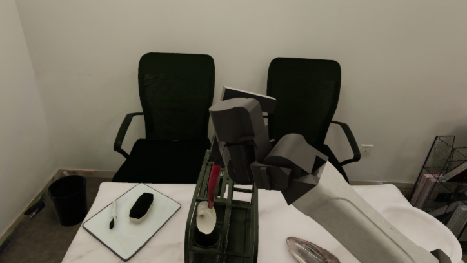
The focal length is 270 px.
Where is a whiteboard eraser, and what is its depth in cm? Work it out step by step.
Location: (145, 202)
Edge pixels: (134, 222), (148, 193)
Apparent size = sqrt((148 - 134)**2 + (222 - 193)**2) = 32 px
True size ~ 11.6 cm
Depth = focal length * true size / apparent size = 270 * 11.6 / 32 = 97.9 cm
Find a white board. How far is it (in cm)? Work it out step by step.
Location: (124, 238)
Edge pixels: (103, 245), (156, 190)
Apparent size = sqrt((156 - 103)**2 + (245 - 190)**2) = 76 px
True size ~ 25.7 cm
Depth = focal length * true size / apparent size = 270 * 25.7 / 76 = 91.3 cm
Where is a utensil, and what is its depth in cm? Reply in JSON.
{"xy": [209, 218], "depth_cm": 61.6}
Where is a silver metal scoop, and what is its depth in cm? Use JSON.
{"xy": [311, 254], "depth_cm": 83.3}
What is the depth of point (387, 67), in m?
1.737
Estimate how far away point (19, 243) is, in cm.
156.1
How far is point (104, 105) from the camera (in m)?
1.842
